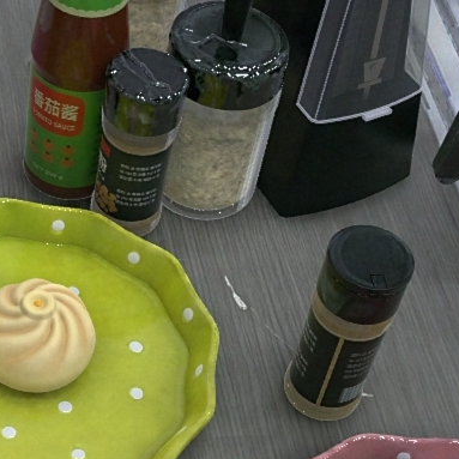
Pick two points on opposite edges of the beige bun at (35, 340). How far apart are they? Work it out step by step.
Actual size ≈ 5.6 cm
Endpoints: (20, 283), (49, 391)
Size in the image = √((49 − 20)² + (391 − 283)²) = 112 px
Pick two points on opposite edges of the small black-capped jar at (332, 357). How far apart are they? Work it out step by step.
Actual size ≈ 3.7 cm
Endpoints: (297, 344), (368, 371)
Size in the image = √((368 − 297)² + (371 − 344)²) = 76 px
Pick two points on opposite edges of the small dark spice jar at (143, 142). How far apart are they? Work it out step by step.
Actual size ≈ 3.7 cm
Endpoints: (103, 133), (171, 148)
Size in the image = √((171 − 103)² + (148 − 133)²) = 70 px
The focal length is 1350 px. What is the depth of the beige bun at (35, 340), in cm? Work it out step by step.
Depth = focal length × actual size / size in the image = 1350 × 5.6 / 112 = 67.5 cm
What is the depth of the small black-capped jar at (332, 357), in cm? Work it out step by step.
Depth = focal length × actual size / size in the image = 1350 × 3.7 / 76 = 65.7 cm
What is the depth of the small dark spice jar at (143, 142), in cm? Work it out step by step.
Depth = focal length × actual size / size in the image = 1350 × 3.7 / 70 = 71.4 cm
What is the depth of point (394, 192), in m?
0.799
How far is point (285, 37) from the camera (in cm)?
70.8
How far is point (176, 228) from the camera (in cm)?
76.2
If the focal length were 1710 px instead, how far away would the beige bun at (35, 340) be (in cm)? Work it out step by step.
Depth = focal length × actual size / size in the image = 1710 × 5.6 / 112 = 85.5 cm
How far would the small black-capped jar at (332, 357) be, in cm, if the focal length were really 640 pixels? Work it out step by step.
Depth = focal length × actual size / size in the image = 640 × 3.7 / 76 = 31.2 cm
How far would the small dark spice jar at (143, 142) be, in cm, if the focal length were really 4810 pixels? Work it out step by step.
Depth = focal length × actual size / size in the image = 4810 × 3.7 / 70 = 254.2 cm
